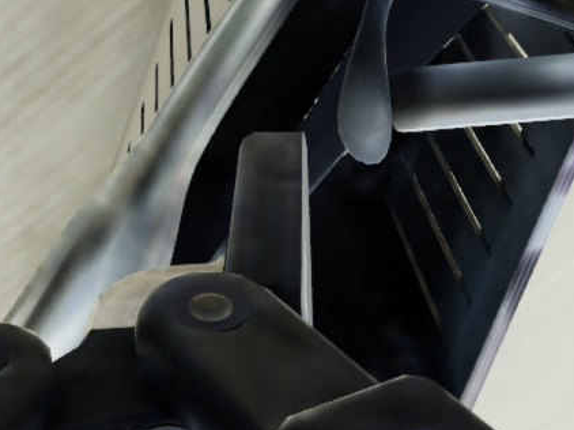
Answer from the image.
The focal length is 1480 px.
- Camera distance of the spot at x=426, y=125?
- 202 mm.
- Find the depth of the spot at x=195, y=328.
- 116 mm.
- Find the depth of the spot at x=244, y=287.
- 120 mm.
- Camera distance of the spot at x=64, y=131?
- 344 mm.
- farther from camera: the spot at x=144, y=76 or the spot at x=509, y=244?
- The spot at x=144, y=76.
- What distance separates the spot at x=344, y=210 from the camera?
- 321 mm.
